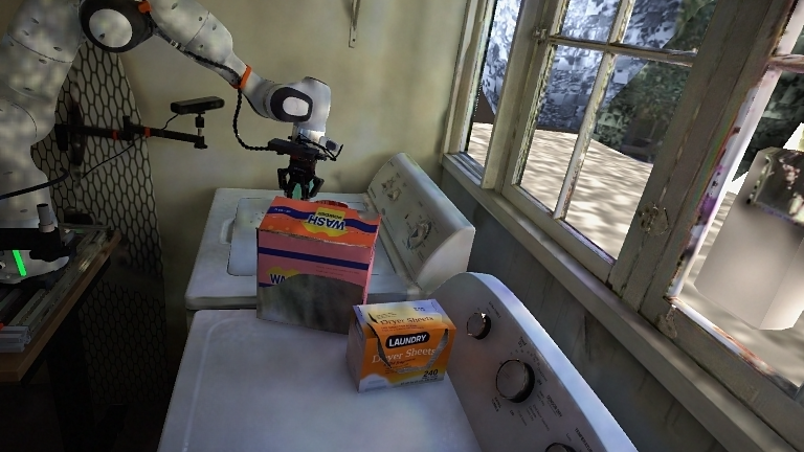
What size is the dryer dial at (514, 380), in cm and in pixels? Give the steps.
True size ~ 6.8 cm
Edges: (505, 399), (524, 362)
Size in pixels = sqrt((524 - 505)**2 + (399 - 362)**2) = 42 px
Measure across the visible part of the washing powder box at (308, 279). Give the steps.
True size ~ 26.6 cm
Edges: (300, 326), (321, 204)
Size in pixels = sqrt((321 - 300)**2 + (326 - 204)**2) = 124 px
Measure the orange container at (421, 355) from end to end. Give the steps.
True size ~ 20.7 cm
Edges: (346, 350), (453, 341)
Size in pixels = sqrt((453 - 346)**2 + (350 - 341)**2) = 107 px
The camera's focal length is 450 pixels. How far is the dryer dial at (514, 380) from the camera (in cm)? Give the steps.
Distance = focal length * true size / size in pixels = 450 * 6.8 / 42 = 72.9 cm
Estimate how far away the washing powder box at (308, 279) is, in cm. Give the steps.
Distance = focal length * true size / size in pixels = 450 * 26.6 / 124 = 96.5 cm
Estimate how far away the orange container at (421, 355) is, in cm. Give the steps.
Distance = focal length * true size / size in pixels = 450 * 20.7 / 107 = 87.1 cm
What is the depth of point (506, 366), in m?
0.774
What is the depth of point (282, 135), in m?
1.648
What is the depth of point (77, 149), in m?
1.439
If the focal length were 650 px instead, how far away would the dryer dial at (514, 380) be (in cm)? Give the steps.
Distance = focal length * true size / size in pixels = 650 * 6.8 / 42 = 105.2 cm
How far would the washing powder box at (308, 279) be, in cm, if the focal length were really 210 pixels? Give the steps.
Distance = focal length * true size / size in pixels = 210 * 26.6 / 124 = 45.0 cm
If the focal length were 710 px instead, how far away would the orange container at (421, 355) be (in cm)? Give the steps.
Distance = focal length * true size / size in pixels = 710 * 20.7 / 107 = 137.4 cm
